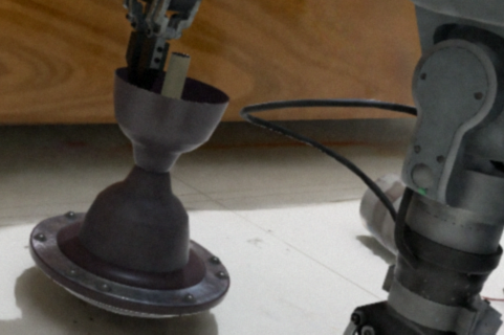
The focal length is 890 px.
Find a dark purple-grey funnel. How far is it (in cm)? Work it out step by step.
Pixel: (181, 128)
Edge pixels: (115, 116), (215, 127)
Apparent span = √((215 - 115)² + (127 - 116)²) = 101 px
Actual span ≈ 9.2 cm
Depth = focal length × actual span / apparent span = 890 × 9.2 / 101 = 81.1 cm
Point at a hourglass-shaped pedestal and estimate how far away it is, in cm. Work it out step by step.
Pixel: (150, 290)
Edge pixels: (28, 244), (227, 294)
Apparent span = √((227 - 28)² + (294 - 244)²) = 205 px
Actual span ≈ 19.1 cm
Depth = focal length × actual span / apparent span = 890 × 19.1 / 205 = 82.9 cm
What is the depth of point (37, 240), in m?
0.838
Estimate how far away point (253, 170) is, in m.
1.414
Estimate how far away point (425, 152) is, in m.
0.555
